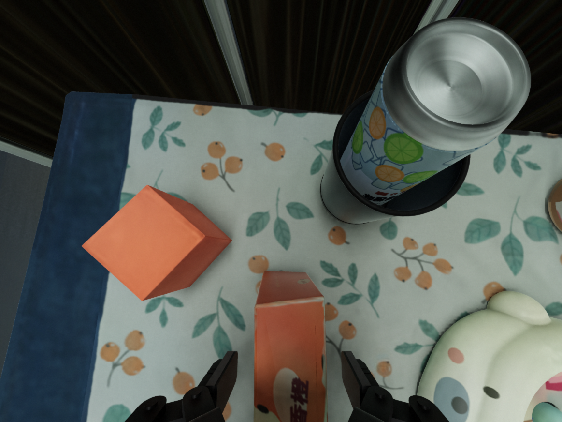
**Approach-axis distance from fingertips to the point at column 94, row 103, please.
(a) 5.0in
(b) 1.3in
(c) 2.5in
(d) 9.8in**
c

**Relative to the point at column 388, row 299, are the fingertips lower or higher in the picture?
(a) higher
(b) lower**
b

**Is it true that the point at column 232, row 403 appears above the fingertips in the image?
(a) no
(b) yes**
a

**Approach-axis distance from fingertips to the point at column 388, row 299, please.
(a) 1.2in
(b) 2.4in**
b

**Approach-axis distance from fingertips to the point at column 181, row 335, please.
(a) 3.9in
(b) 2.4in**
b

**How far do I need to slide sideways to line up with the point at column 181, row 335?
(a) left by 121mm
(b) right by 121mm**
a

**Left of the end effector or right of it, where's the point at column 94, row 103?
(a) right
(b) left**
b

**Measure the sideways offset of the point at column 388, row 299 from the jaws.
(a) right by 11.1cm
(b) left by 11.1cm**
a

